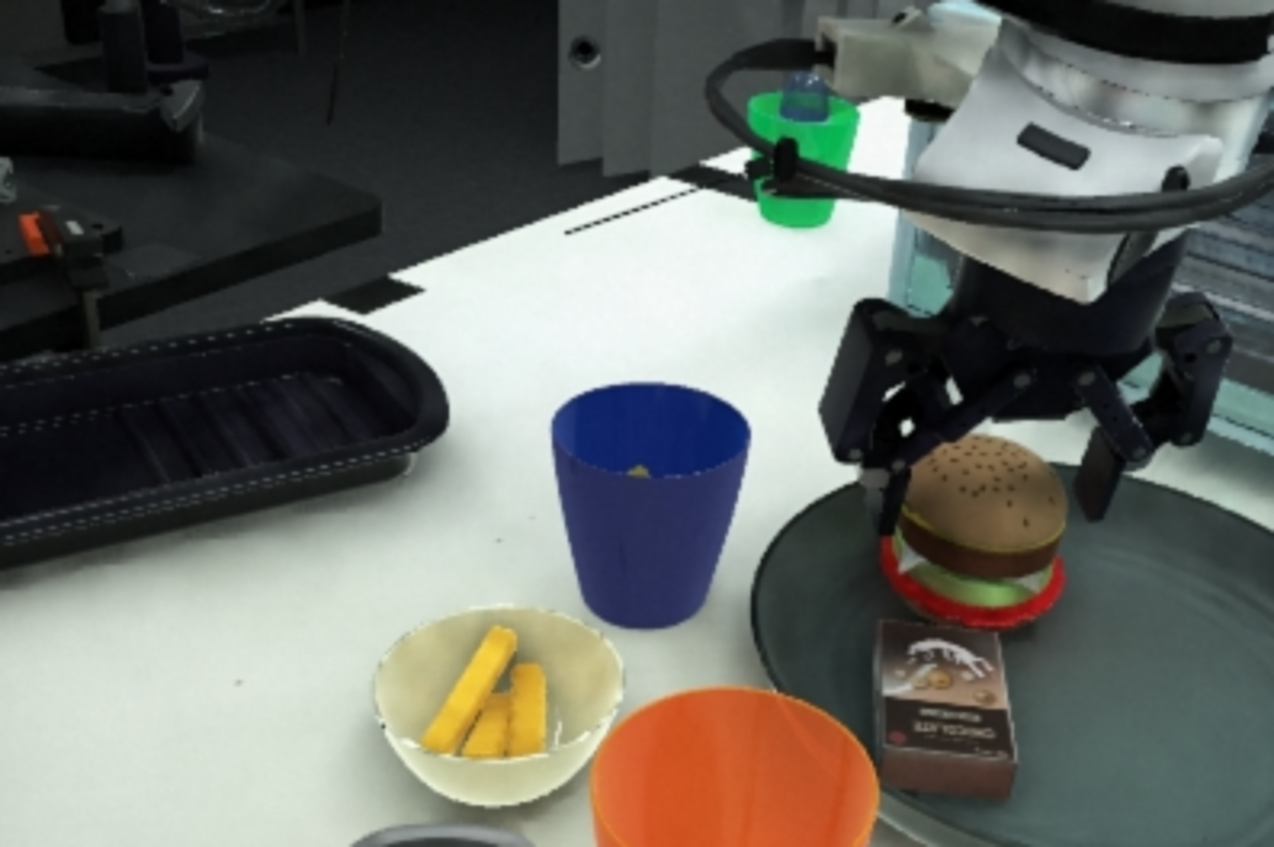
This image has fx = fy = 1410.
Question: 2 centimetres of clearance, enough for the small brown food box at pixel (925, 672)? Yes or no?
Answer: No.

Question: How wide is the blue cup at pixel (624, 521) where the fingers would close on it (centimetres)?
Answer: 6.6 centimetres.

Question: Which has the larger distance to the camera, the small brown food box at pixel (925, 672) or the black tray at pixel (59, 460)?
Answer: The black tray.

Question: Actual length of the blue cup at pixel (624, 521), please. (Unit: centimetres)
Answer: 10.1 centimetres.

